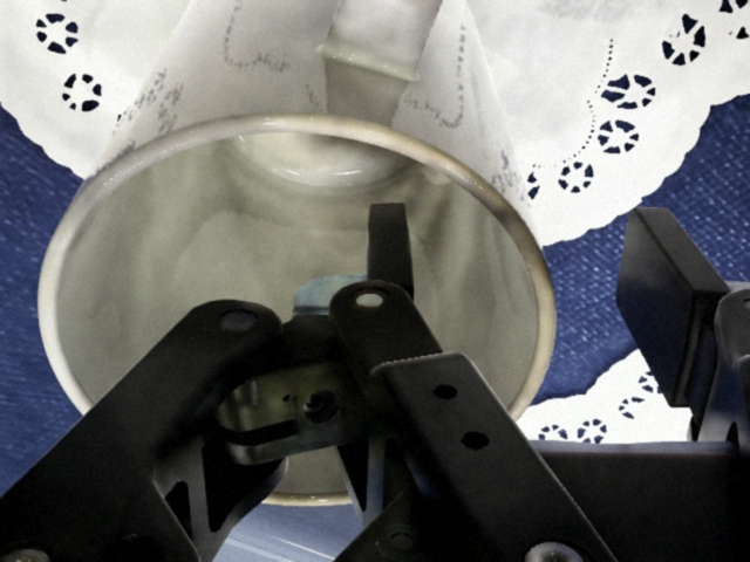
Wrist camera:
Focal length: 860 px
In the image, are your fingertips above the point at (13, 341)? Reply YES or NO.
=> YES
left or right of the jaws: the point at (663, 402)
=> Right
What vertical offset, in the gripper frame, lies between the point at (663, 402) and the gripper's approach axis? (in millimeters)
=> 122 mm down
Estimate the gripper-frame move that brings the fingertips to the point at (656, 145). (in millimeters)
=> 59 mm to the right, 11 mm down, 94 mm forward
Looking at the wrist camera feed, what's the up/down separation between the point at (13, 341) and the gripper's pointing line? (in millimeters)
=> 95 mm down
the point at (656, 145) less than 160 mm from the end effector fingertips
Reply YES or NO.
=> YES
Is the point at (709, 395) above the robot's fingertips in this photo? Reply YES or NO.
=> NO
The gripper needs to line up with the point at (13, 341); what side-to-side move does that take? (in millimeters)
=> 161 mm to the left
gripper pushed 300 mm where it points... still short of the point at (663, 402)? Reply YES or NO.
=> NO
